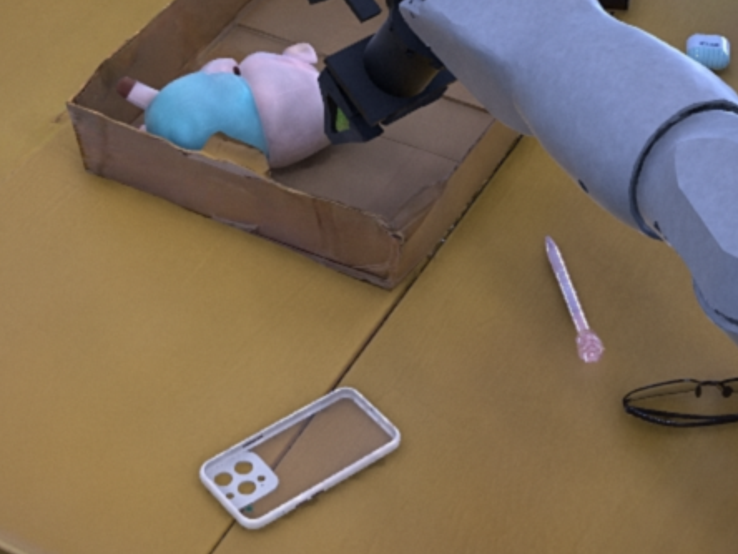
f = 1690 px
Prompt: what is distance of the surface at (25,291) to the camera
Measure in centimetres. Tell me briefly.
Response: Approximately 147 cm.

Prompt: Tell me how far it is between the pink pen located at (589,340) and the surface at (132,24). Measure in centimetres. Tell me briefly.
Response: Just about 66 cm.

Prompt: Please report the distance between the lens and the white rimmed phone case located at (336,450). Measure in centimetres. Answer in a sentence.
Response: That's 134 cm.

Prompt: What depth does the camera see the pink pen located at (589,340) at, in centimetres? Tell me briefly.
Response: Around 140 cm.

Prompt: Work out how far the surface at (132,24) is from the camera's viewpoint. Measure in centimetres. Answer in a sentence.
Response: I'd estimate 179 cm.

